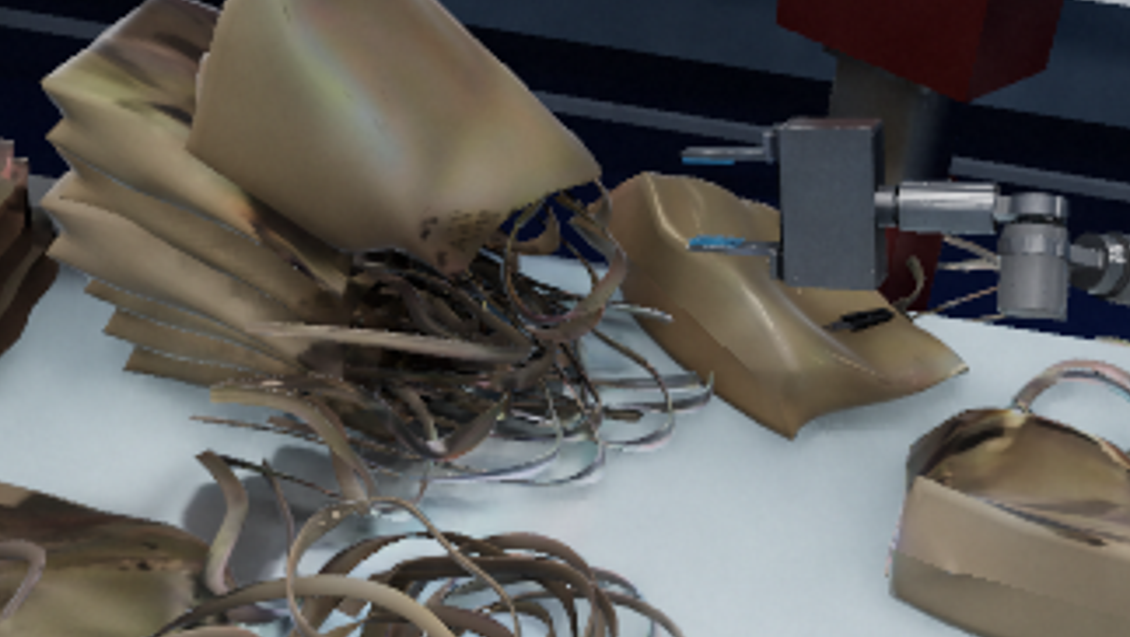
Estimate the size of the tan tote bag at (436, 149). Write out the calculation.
Physical size ~ 42.9 cm
Edge pixels: (224, 8), (626, 276)
Size in the image = sqrt((626 - 224)**2 + (276 - 8)**2) = 483 px
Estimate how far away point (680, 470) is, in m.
1.384
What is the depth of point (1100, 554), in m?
1.157
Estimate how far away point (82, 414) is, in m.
1.336
